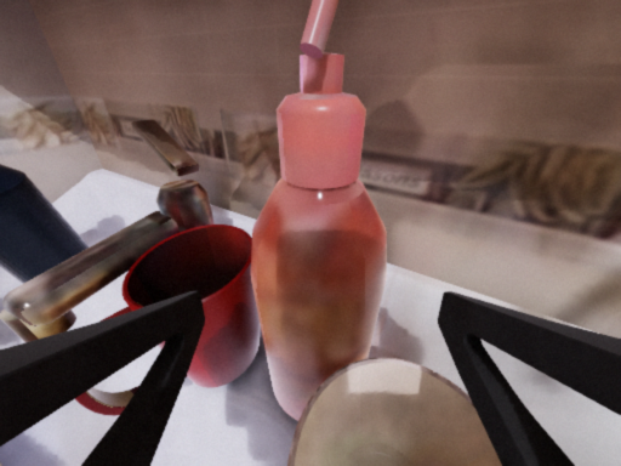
end effector approach offset of the brownish metal tap @ (53, 314) (cm) ... 3.0
viewer distance to the surface at (542, 291) (cm) ... 15.3
jaw alignment to the brownish metal tap @ (53, 314) (cm; count left and down as positive) ... [14.1, 2.8]
vertical TCP jog to the surface at (397, 158) in wrist frame (cm; use signs: + is down) ... -4.8
the surface at (84, 261) lateral offset from jaws (cm; positive means left) ... 13.7
sideways alignment to the surface at (542, 291) (cm; positive means left) ... -14.3
